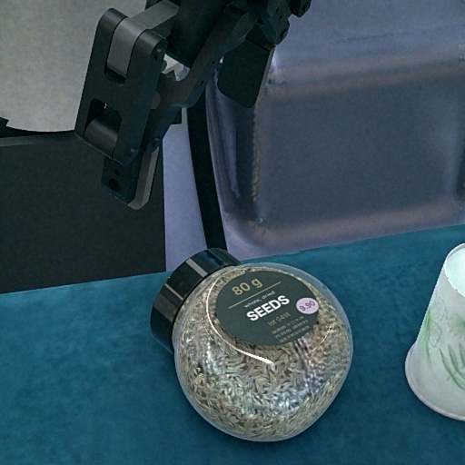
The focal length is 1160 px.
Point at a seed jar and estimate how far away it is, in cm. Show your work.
Position in the image: (287, 365)
Opposite edges: (210, 423), (310, 274)
Apparent size = √((310 − 210)² + (423 − 274)²) = 179 px
Real size ≈ 9.6 cm
Depth = focal length × real size / apparent size = 1160 × 9.6 / 179 = 62.2 cm
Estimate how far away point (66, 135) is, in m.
0.825
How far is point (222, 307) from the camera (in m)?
0.605
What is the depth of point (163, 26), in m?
0.437
